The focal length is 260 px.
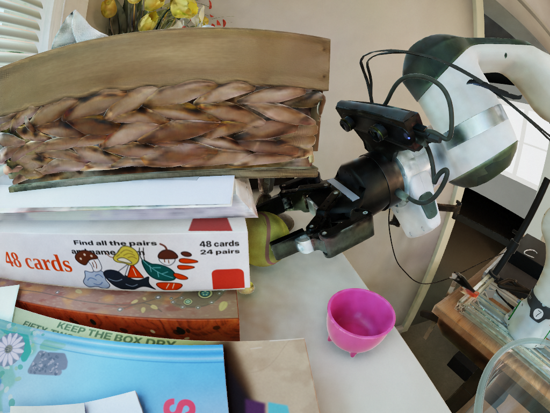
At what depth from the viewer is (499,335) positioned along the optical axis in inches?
19.31

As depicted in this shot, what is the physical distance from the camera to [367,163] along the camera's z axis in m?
0.283

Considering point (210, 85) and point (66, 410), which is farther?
point (210, 85)

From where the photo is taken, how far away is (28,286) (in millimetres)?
140

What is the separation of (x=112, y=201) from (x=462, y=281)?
0.956 meters

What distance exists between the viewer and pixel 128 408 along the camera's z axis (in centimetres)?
8.0

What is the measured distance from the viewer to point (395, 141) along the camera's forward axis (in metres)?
0.239

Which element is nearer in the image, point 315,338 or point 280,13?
point 315,338

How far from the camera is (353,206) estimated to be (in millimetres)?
265

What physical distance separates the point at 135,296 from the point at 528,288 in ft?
4.061

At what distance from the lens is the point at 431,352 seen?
1.215 metres

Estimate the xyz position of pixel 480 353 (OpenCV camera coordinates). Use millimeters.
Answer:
(611, 437, 506)

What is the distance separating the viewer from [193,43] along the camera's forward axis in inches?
6.04

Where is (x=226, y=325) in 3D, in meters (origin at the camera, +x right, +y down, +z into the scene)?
(-0.032, 0.079, 0.158)

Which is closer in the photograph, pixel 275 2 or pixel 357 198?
pixel 357 198

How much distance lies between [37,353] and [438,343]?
1867 mm

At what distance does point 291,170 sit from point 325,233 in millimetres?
68
